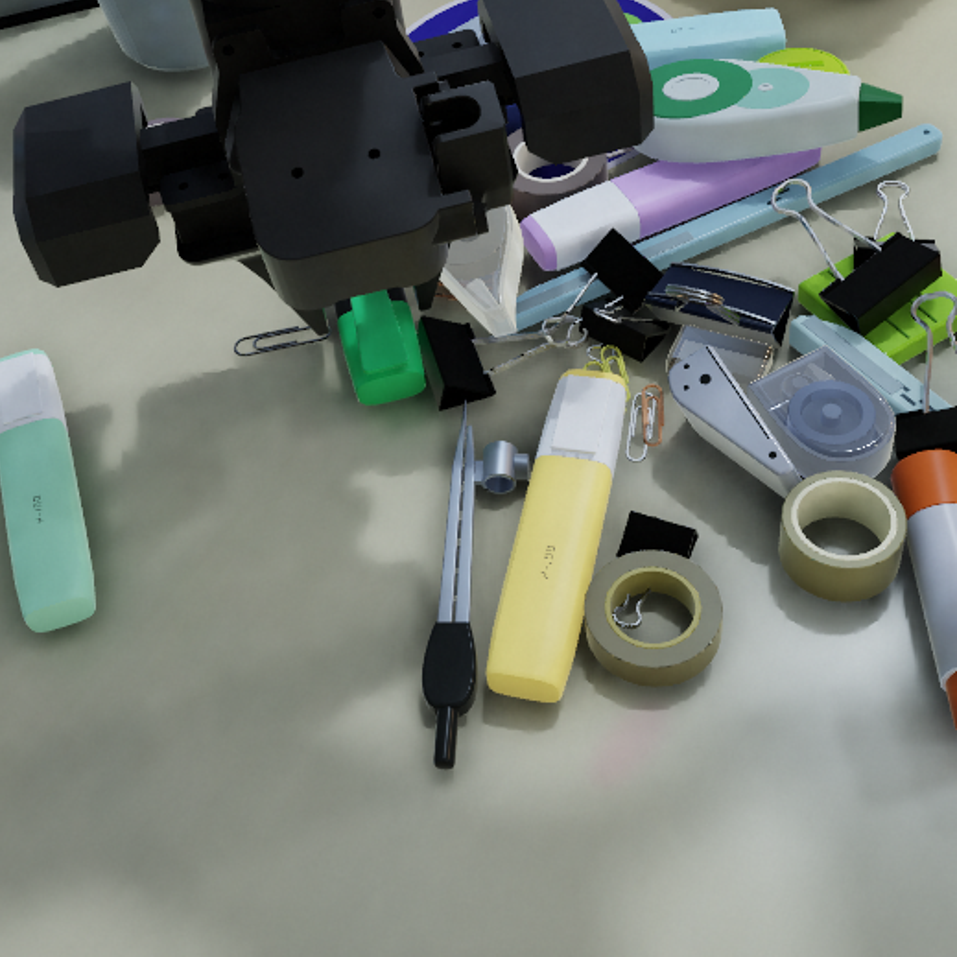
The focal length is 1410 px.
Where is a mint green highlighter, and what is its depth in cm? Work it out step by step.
Location: (59, 578)
Edge pixels: (7, 531), (82, 519)
Span in pixels = sqrt((82 - 7)^2 + (531 - 519)^2) = 76 px
Real span: about 2.4 cm
Depth = focal length * real span / span in pixels = 1410 * 2.4 / 76 = 44.5 cm
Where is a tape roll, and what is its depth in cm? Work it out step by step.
Location: (832, 487)
Edge pixels: (832, 600), (851, 472)
Span in pixels = sqrt((851 - 832)^2 + (600 - 472)^2) = 129 px
Real span: about 3.7 cm
Depth = focal length * real span / span in pixels = 1410 * 3.7 / 129 = 40.4 cm
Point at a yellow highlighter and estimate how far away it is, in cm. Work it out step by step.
Location: (567, 530)
Edge pixels: (507, 568), (587, 586)
Span in pixels = sqrt((587 - 507)^2 + (586 - 568)^2) = 82 px
Real span: about 2.3 cm
Depth = focal length * real span / span in pixels = 1410 * 2.3 / 82 = 39.5 cm
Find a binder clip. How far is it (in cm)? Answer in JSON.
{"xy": [620, 268], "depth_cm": 47.7}
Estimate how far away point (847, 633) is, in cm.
39.0
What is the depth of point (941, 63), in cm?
53.7
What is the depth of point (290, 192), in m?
0.35
